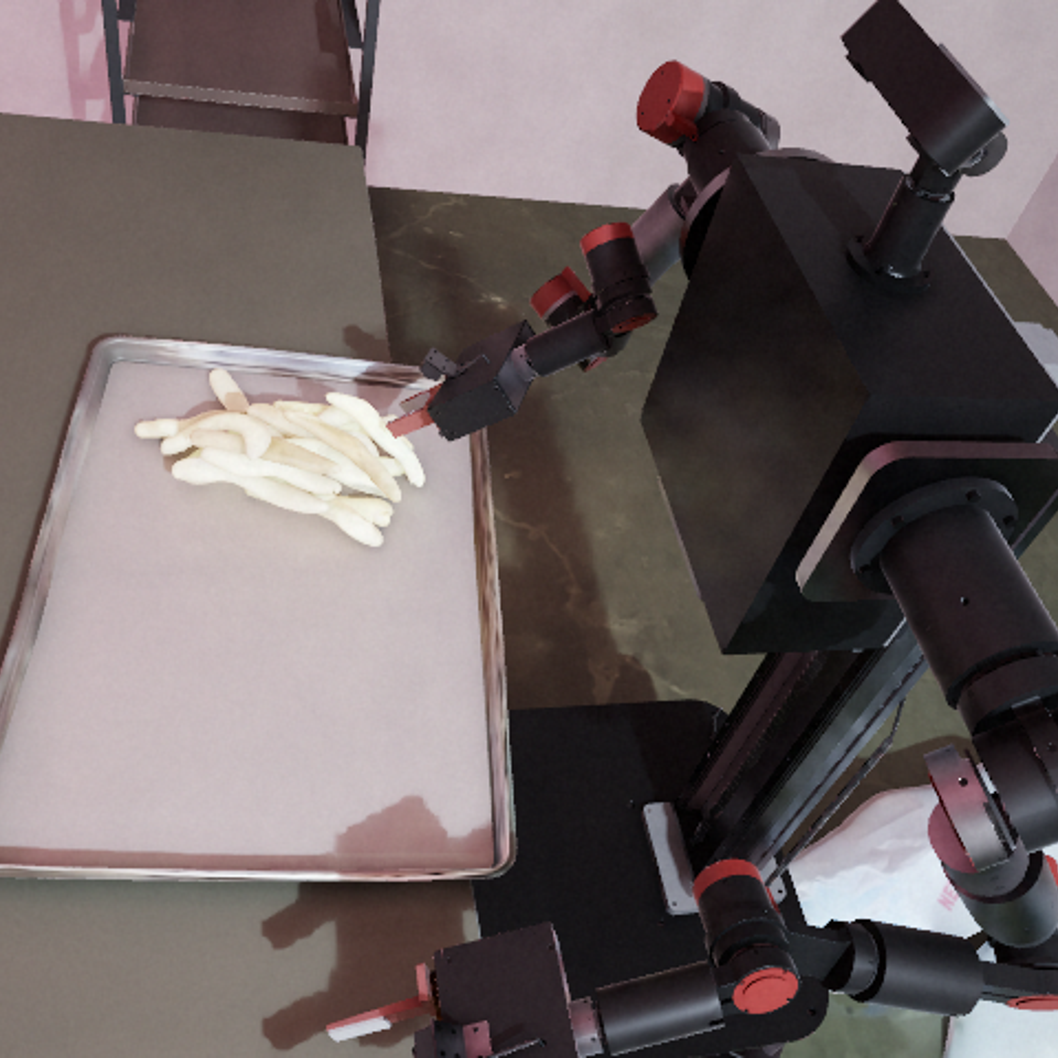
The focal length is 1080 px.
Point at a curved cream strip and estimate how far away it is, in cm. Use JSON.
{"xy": [375, 426], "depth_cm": 122.7}
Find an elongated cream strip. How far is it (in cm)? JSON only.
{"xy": [203, 470], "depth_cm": 116.3}
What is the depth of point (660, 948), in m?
1.539
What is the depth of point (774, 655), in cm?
133.6
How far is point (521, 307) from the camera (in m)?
2.972
